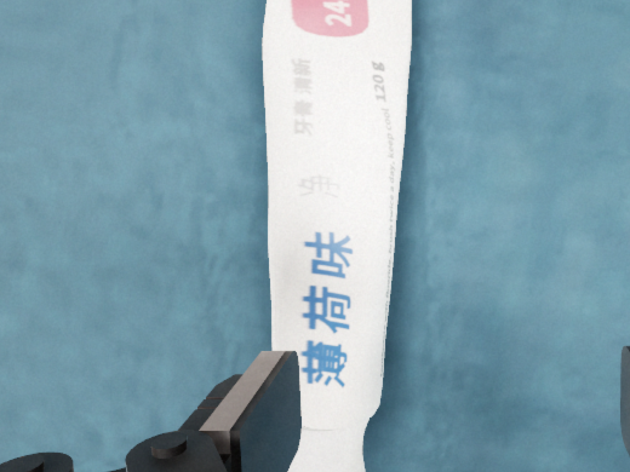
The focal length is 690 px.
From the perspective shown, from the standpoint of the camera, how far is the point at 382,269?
221mm

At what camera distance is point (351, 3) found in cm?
21.6

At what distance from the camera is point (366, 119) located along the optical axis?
0.704 ft

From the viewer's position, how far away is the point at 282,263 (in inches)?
8.85

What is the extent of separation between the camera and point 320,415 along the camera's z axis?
22.2 cm

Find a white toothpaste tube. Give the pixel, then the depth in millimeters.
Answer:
(359, 69), 215 millimeters

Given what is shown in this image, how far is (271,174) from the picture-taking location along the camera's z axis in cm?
22.7

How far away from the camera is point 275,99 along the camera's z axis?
0.225 meters

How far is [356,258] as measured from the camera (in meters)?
0.217

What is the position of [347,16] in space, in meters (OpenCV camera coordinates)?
(0.011, -0.071, 0.216)

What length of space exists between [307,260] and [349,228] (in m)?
0.016

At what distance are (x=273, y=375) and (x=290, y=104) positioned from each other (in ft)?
0.352

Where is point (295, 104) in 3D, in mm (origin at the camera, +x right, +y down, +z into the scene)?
(-5, -43, 221)

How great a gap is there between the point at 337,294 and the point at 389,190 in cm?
3.6
